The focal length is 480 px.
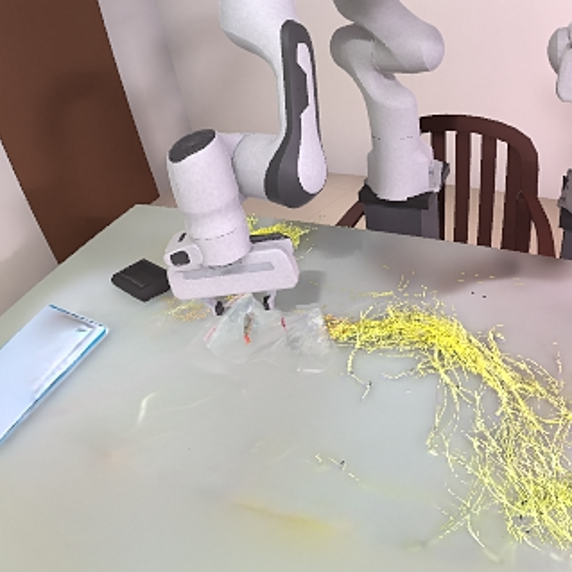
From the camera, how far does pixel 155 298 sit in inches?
37.61

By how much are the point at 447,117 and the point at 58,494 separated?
1.227 m

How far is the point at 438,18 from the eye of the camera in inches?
78.93

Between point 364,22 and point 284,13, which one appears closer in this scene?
point 284,13

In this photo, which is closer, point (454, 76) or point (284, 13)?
point (284, 13)

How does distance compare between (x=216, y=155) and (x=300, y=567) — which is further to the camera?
(x=216, y=155)

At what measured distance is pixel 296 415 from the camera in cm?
65.5

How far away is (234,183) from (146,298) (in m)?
0.409

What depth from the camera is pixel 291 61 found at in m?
0.572

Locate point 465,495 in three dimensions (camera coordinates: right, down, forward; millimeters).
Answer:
(209, 250, 499)

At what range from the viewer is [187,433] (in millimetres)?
667

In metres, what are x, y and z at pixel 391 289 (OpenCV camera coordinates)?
(0.186, 0.006, 0.825)

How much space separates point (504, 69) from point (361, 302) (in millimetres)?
1844

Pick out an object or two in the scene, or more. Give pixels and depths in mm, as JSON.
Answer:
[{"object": "large clear plastic bag", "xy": [314, 352], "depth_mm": 709}]

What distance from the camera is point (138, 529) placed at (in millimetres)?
549

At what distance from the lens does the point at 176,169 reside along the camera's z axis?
0.592 metres

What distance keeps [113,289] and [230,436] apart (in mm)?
520

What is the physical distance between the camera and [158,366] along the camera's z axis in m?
0.792
